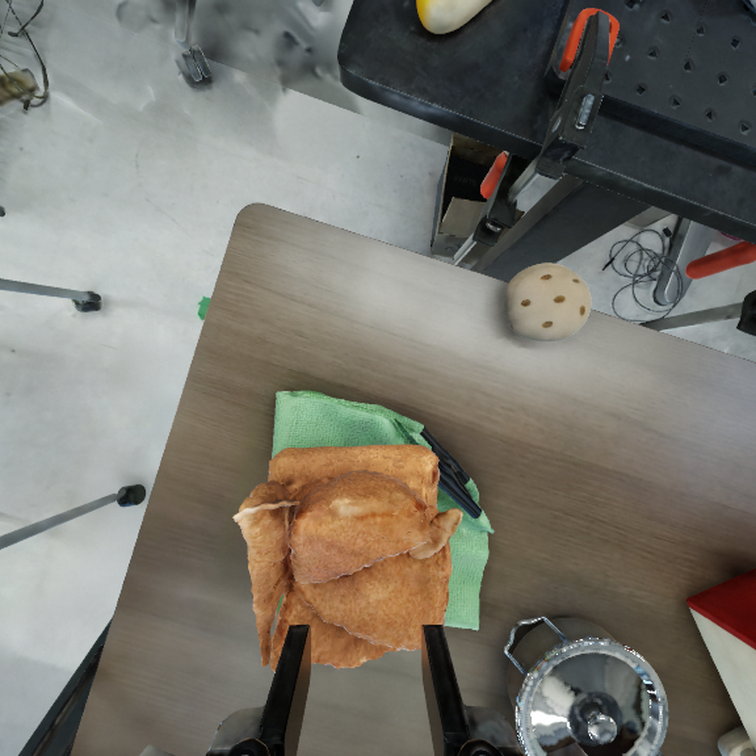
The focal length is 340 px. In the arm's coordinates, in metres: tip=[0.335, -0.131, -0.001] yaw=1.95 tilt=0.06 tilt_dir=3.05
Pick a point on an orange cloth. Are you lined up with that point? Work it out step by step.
Orange cloth: at (391, 568)
Going straight down, the gripper lands at: (364, 565)
Error right in the picture ~ 0.013 m
Error up in the picture ~ 0.000 m
Picture right, in the arm's axes = (cos(yaw), sin(yaw)) = (cos(1.95), sin(1.95)) = (-0.370, 0.929)
Picture up, in the arm's axes = (-sin(yaw), cos(yaw)) = (-0.929, -0.370)
Move = error right * picture right + error up * picture up = 0.013 * (-0.370, 0.929) + 0.000 * (-0.929, -0.370) = (-0.005, 0.012) m
New position = tip + move = (0.335, -0.131) + (-0.005, 0.012) = (0.330, -0.119) m
Length of the move = sqrt((-0.005)**2 + 0.012**2) = 0.013 m
Lined up (within 0.02 m)? 0.013 < 0.02, so yes
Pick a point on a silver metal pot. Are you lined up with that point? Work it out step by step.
Silver metal pot: at (547, 635)
Going straight down, the gripper lands at: (364, 565)
Error right in the picture ~ 0.127 m
Error up in the picture ~ -0.084 m
Picture right, in the arm's axes = (cos(yaw), sin(yaw)) = (cos(1.95), sin(1.95)) = (-0.370, 0.929)
Picture up, in the arm's axes = (-sin(yaw), cos(yaw)) = (-0.929, -0.370)
Move = error right * picture right + error up * picture up = 0.127 * (-0.370, 0.929) + (-0.084) * (-0.929, -0.370) = (0.031, 0.149) m
New position = tip + move = (0.335, -0.131) + (0.031, 0.149) = (0.366, 0.018) m
Length of the move = sqrt(0.031**2 + 0.149**2) = 0.152 m
Lined up (within 0.02 m)? 0.152 >= 0.02, so no
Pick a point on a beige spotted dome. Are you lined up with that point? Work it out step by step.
Beige spotted dome: at (558, 314)
Going straight down, the gripper lands at: (364, 565)
Error right in the picture ~ 0.124 m
Error up in the picture ~ 0.136 m
Picture right, in the arm's axes = (cos(yaw), sin(yaw)) = (cos(1.95), sin(1.95)) = (-0.370, 0.929)
Picture up, in the arm's axes = (-sin(yaw), cos(yaw)) = (-0.929, -0.370)
Move = error right * picture right + error up * picture up = 0.124 * (-0.370, 0.929) + 0.136 * (-0.929, -0.370) = (-0.172, 0.065) m
New position = tip + move = (0.335, -0.131) + (-0.172, 0.065) = (0.163, -0.066) m
Length of the move = sqrt((-0.172)**2 + 0.065**2) = 0.184 m
Lined up (within 0.02 m)? 0.184 >= 0.02, so no
